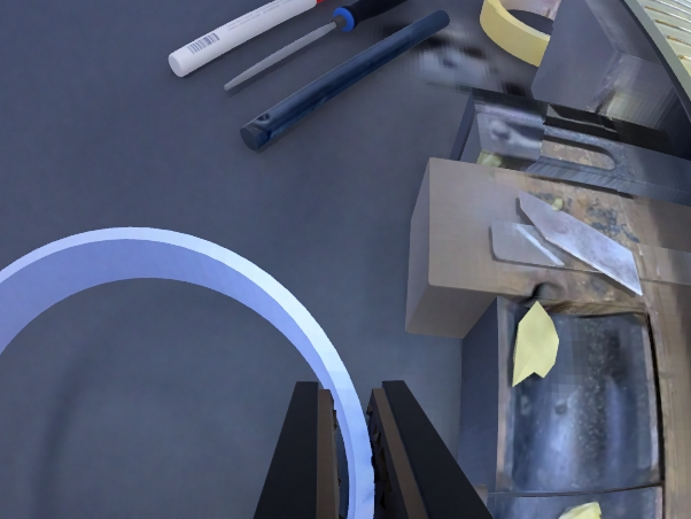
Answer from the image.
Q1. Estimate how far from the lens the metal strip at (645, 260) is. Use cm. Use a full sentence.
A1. In camera coordinates, the metal strip at (645, 260) has a depth of 15.0 cm.

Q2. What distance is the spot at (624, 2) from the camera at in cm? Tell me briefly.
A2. The spot at (624, 2) sits 16.4 cm from the camera.

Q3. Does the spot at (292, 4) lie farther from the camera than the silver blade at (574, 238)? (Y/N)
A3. Y

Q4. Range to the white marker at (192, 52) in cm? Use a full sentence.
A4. The range from the camera to the white marker at (192, 52) is 24.4 cm.

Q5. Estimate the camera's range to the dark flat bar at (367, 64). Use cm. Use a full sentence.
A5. The image puts the dark flat bar at (367, 64) at a depth of 24.8 cm.

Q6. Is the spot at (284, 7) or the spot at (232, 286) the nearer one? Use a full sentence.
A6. Of the two, the spot at (284, 7) and the spot at (232, 286), the one nearest the camera is the spot at (232, 286).

